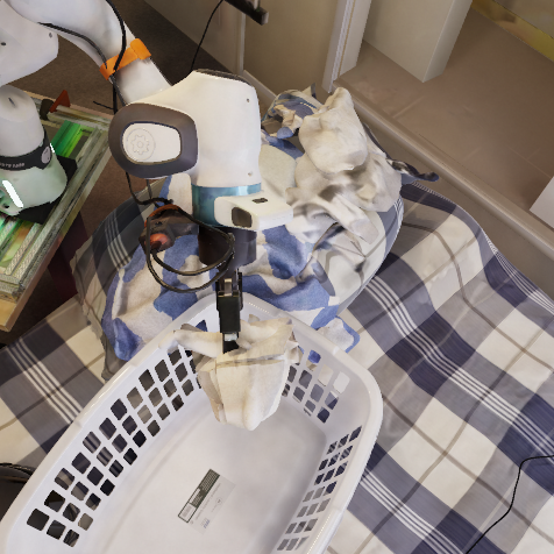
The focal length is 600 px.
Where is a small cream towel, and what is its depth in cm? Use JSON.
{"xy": [263, 364], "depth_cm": 78.0}
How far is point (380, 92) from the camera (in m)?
2.241
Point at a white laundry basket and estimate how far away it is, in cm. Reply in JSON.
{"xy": [186, 497], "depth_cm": 113.7}
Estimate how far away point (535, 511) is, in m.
1.201
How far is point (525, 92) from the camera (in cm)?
236.1
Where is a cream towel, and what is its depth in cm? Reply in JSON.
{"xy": [336, 191], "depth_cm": 109.7}
